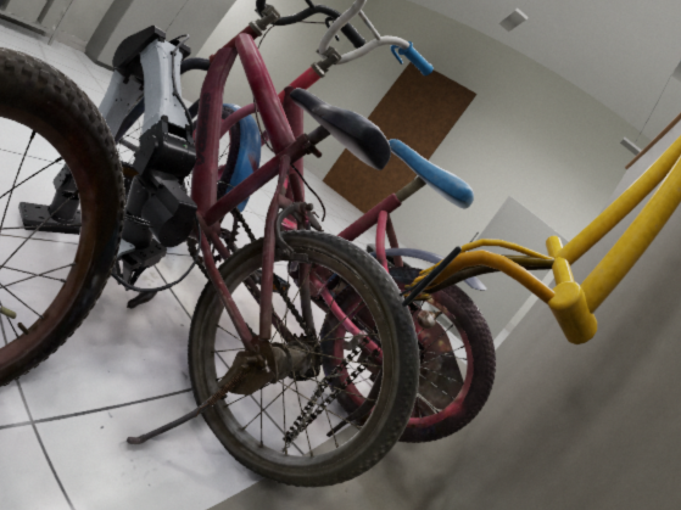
Give the depth of the dark red bicycle at (336, 255) relative to the camera. Answer in metres.
0.503

If you stretched a string from the dark red bicycle at (336, 255) straight to the spot at (318, 77), how long would it be, in metres?
0.501

which one is more distant the spot at (670, 422) or the spot at (1, 447)
spot at (1, 447)

Using depth, how far is the spot at (396, 379) from the spot at (670, 422), in metres?
0.307

